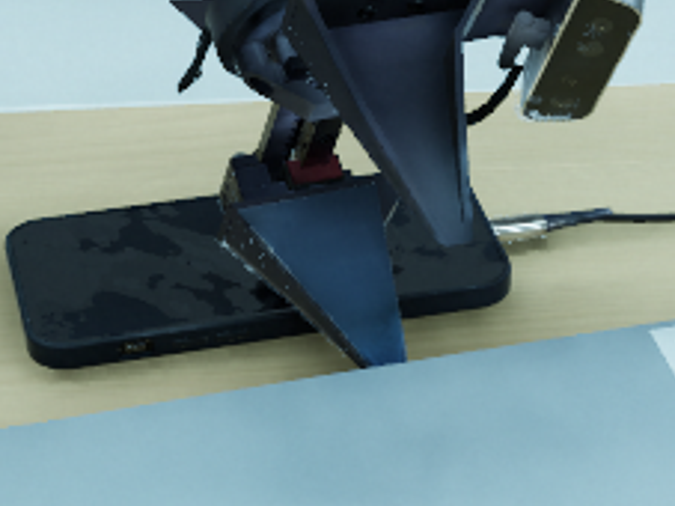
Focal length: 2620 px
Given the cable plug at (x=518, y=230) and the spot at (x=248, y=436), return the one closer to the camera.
The spot at (x=248, y=436)

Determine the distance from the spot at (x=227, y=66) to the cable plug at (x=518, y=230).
13.5 centimeters

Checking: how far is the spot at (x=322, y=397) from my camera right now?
80.0 centimeters

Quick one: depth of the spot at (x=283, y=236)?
83.8 centimeters

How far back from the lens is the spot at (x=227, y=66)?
82.6 centimeters

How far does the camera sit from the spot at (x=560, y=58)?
83.2 centimeters

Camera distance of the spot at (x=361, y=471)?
76.8 centimeters

